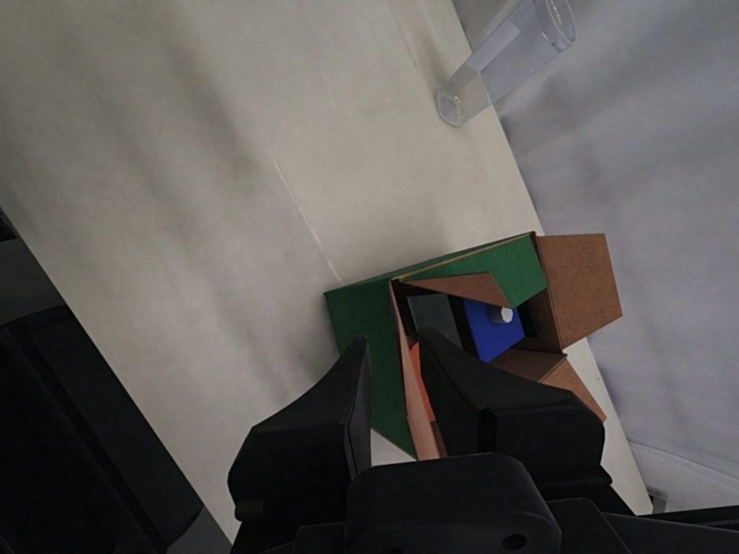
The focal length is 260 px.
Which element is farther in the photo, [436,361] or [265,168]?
[265,168]

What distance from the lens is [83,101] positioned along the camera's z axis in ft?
0.68

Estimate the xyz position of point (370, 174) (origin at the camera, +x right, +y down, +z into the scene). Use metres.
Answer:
(0.001, -0.136, 0.345)

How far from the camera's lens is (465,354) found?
0.292 feet

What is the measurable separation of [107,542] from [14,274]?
67.5 cm

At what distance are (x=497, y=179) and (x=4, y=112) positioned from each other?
603 mm

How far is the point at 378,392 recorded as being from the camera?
227mm

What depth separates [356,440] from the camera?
0.06 metres

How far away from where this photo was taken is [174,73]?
0.796ft

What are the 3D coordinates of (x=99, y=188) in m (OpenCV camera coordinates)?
(-0.214, -0.070, 0.205)

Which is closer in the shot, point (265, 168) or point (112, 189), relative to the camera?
point (112, 189)

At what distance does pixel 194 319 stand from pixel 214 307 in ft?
0.06

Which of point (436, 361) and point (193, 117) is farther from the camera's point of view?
point (193, 117)

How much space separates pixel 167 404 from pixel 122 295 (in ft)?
0.31

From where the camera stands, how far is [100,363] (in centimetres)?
59.0

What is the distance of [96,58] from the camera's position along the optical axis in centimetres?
21.5

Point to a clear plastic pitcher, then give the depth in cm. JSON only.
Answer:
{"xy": [525, 48], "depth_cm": 32.1}

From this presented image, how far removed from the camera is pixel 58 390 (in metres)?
0.53
